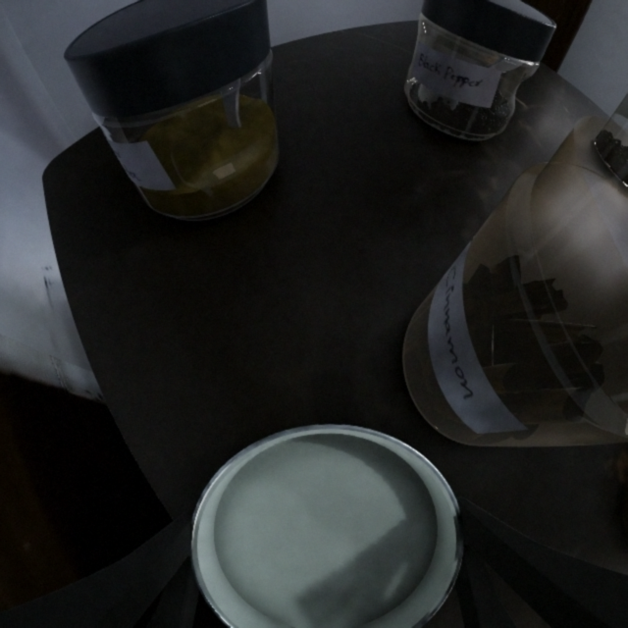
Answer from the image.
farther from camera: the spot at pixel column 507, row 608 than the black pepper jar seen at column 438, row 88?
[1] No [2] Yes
1
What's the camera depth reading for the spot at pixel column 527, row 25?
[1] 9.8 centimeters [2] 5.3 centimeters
1
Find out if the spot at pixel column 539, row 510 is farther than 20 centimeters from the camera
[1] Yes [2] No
2
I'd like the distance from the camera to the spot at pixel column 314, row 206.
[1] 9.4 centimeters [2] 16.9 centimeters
2
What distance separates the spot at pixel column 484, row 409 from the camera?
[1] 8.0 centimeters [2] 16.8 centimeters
1
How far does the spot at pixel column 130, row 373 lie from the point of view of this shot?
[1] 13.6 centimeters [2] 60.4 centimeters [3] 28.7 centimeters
1
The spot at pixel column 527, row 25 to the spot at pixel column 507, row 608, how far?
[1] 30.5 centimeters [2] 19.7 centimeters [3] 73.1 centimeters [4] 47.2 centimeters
1
